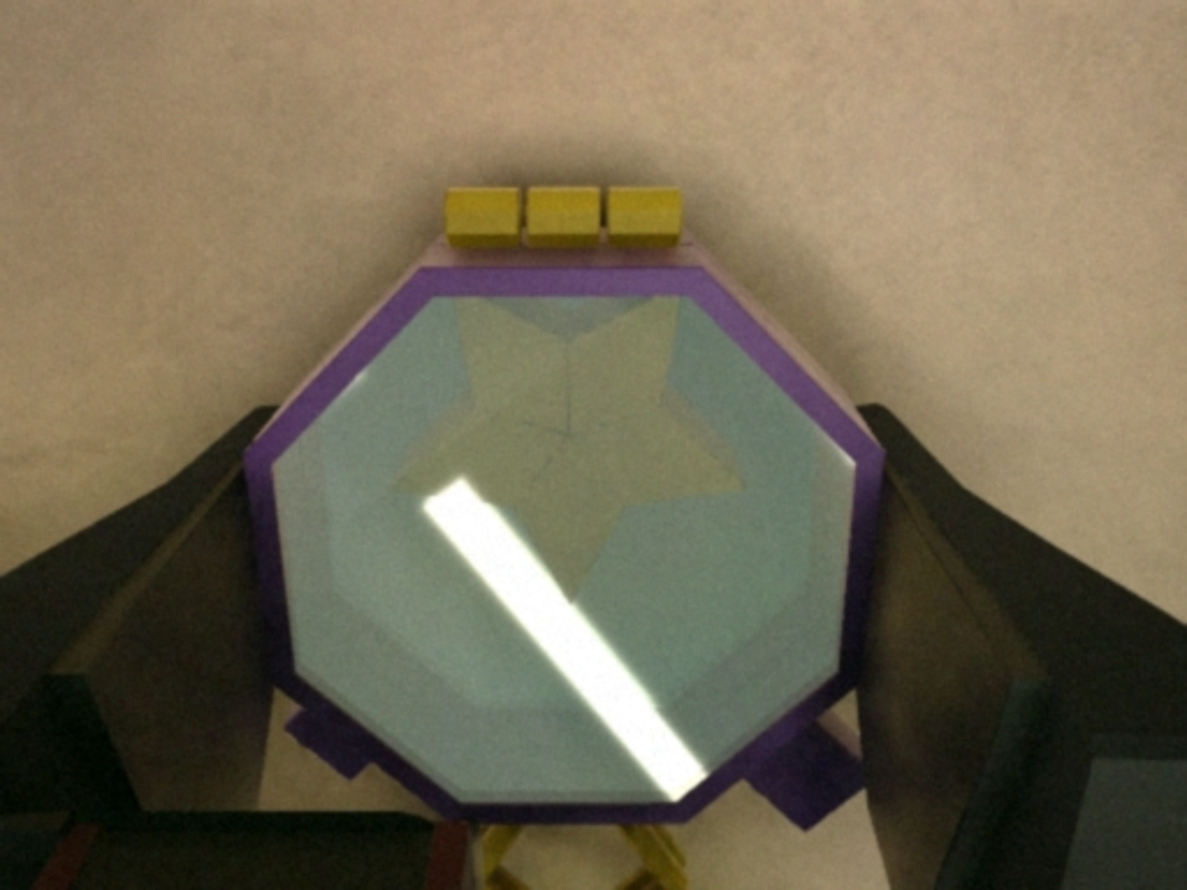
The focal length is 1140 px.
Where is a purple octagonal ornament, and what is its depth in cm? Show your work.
Pixel: (483, 522)
Endpoints: (564, 188), (564, 824)
Size in pixels = 824 - 188 = 636 px
True size ≈ 8.6 cm
Distance = focal length × true size / size in pixels = 1140 × 8.6 / 636 = 15.4 cm
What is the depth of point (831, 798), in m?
0.16
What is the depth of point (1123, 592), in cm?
11.4
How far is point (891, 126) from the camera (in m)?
0.15
